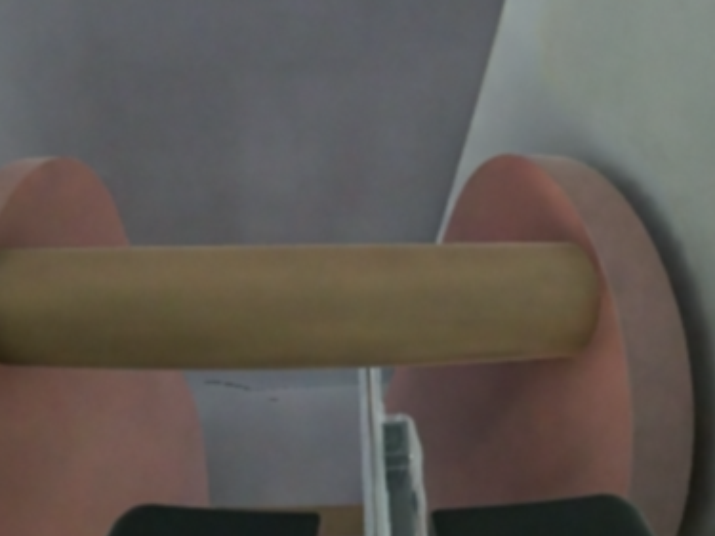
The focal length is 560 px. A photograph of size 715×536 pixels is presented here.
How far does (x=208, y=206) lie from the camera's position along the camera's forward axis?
0.364 meters

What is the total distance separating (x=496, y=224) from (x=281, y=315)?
4.15 inches

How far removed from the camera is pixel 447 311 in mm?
123

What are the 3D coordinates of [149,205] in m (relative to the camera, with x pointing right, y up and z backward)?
(-0.139, 0.042, -0.355)

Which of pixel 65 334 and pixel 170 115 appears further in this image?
pixel 170 115

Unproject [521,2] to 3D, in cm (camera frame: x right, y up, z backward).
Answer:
(7.5, 12.2, -22.9)

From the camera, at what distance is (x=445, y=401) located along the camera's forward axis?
26.5 cm

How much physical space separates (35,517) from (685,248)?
0.196 m

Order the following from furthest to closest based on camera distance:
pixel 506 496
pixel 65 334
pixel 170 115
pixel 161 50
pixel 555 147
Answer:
pixel 170 115 → pixel 161 50 → pixel 555 147 → pixel 506 496 → pixel 65 334

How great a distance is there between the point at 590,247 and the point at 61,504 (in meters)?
0.174

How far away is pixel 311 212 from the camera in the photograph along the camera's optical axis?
1.249 ft

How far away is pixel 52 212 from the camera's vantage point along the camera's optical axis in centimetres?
16.0

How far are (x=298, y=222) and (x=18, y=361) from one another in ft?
0.909

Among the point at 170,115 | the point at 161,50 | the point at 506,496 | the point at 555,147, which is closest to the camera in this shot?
the point at 506,496

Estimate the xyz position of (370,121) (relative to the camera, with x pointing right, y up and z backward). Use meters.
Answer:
(0.008, 0.086, -0.322)

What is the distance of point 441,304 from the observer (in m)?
0.123

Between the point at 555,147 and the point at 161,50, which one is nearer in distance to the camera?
the point at 555,147

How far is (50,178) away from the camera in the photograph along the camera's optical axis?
0.157m

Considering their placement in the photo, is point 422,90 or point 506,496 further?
point 422,90

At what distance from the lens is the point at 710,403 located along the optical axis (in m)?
0.121

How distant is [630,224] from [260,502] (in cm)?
48.6

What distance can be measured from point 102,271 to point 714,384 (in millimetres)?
151

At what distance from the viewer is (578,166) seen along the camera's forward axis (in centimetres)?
16.4
